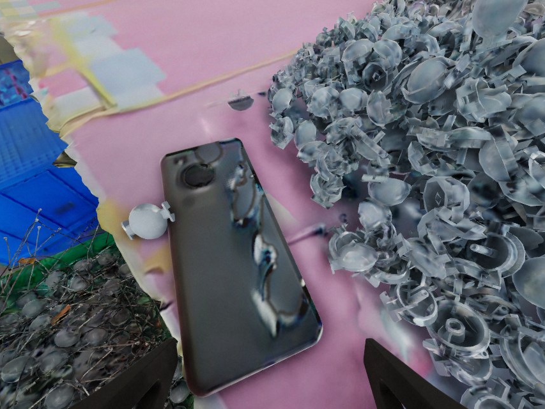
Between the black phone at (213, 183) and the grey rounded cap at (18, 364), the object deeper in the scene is the grey rounded cap.
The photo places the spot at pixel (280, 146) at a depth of 6.5 in.
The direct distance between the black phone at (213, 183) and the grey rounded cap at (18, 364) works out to 12.2 in.
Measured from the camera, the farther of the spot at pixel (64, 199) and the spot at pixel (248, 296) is the spot at pixel (64, 199).
